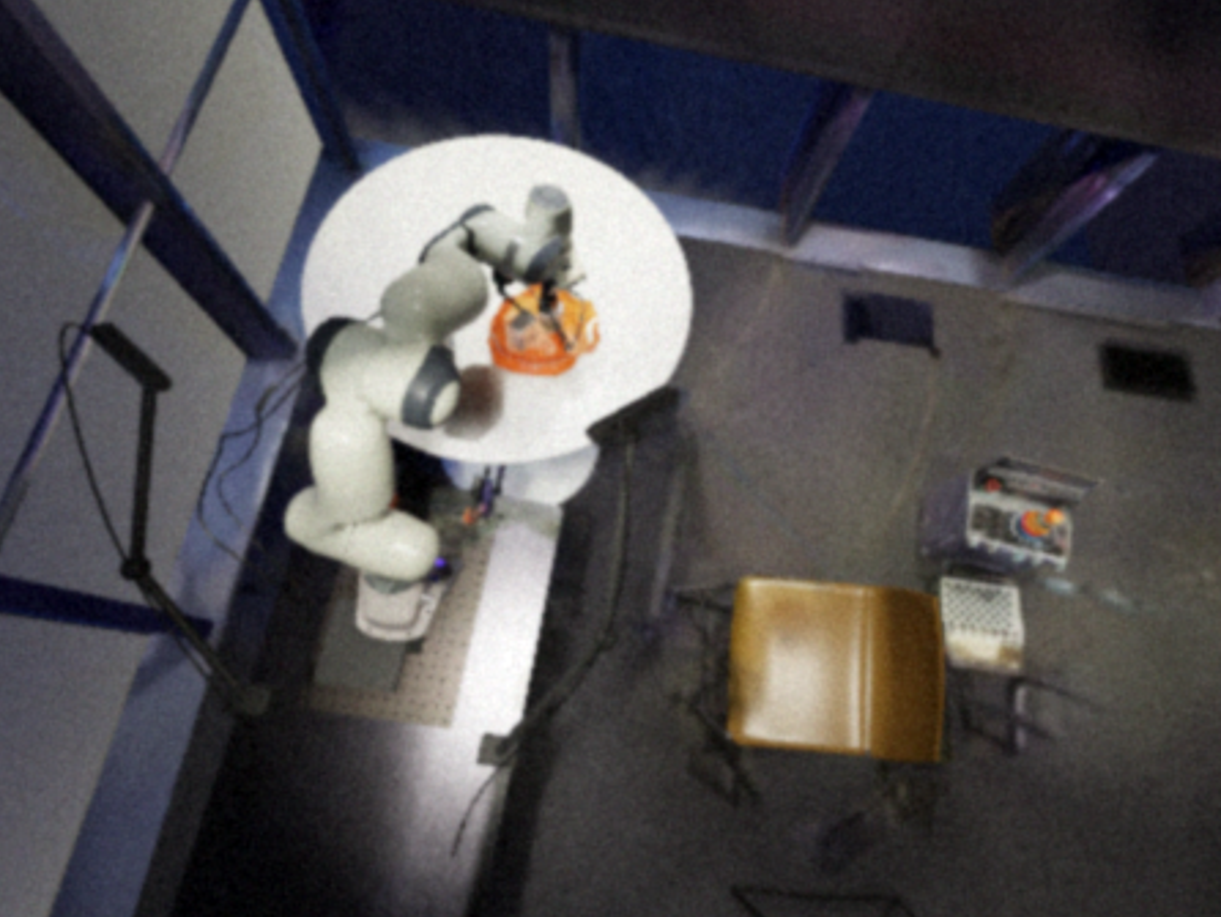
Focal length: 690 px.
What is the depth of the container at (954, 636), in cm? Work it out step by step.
Real size: about 31.2 cm
Edges: (945, 643), (1023, 646)
Size in the image = sqrt((1023 - 945)^2 + (646 - 643)^2) = 78 px
Depth = focal length * real size / size in the image = 690 * 31.2 / 78 = 276.0 cm
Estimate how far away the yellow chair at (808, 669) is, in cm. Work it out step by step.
Real size: about 42.1 cm
Edges: (801, 749), (816, 580)
Size in the image = sqrt((816 - 801)^2 + (749 - 580)^2) = 170 px
Depth = focal length * real size / size in the image = 690 * 42.1 / 170 = 170.9 cm
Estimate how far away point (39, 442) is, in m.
1.50
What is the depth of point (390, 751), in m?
1.40
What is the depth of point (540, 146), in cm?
182.5
